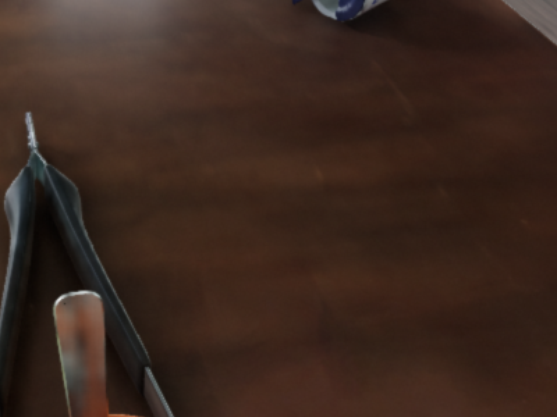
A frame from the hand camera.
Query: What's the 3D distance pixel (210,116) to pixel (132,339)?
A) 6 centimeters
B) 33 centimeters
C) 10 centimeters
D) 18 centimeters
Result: D
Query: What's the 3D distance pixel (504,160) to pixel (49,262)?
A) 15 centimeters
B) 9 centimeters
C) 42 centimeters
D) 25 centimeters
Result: D
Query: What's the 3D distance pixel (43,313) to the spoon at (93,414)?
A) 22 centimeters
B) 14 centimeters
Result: B
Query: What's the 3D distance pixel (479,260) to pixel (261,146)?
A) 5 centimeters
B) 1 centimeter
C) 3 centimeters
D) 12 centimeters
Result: D
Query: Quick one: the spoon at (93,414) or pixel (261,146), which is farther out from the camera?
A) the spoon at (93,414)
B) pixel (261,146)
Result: B
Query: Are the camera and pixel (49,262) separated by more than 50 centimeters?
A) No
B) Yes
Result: A
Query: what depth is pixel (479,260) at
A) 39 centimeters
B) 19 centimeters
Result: A
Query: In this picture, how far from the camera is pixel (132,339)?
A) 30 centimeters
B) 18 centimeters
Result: A
